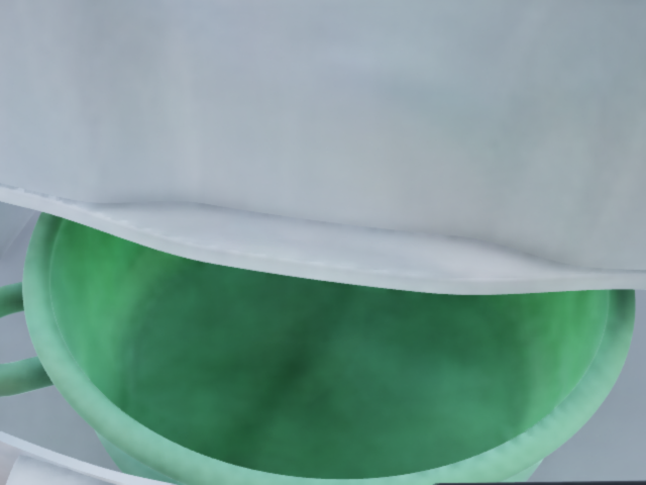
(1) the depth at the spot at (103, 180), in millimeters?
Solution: ~142 mm
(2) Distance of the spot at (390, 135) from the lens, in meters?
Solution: ~0.128 m
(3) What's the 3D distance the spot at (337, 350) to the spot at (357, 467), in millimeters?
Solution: ~41 mm
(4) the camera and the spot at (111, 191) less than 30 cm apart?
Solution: Yes
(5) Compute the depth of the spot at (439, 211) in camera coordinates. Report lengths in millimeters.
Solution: ~139 mm
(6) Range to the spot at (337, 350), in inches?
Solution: ~8.6 in
